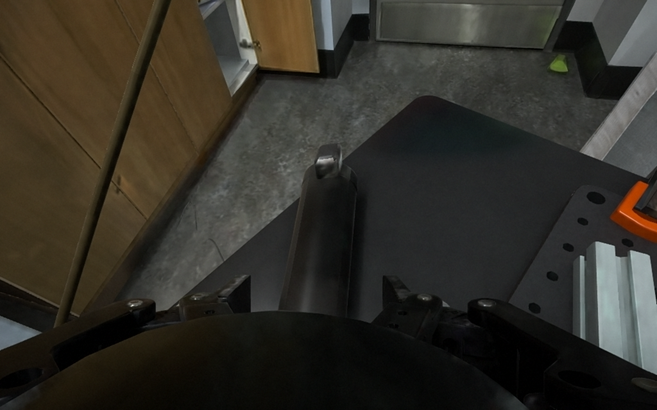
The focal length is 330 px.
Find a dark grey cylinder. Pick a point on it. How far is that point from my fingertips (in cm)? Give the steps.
Where the fingertips would meet: at (316, 293), depth ≈ 16.3 cm
Dark grey cylinder: at (321, 270), depth ≈ 18.3 cm
Forward = object depth - fingertip depth = 18.3 - 16.3 = 2.0 cm
Right of the fingertips ≈ 0.2 cm
Down from the fingertips ≈ -0.8 cm
Total distance = sqrt(forward^2 + right^2 + down^2) = sqrt(2.0^2 + 0.2^2 + (-0.8)^2) = 2.2 cm
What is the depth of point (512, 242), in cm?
22.7
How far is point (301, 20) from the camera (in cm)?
143.7
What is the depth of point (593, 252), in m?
0.177
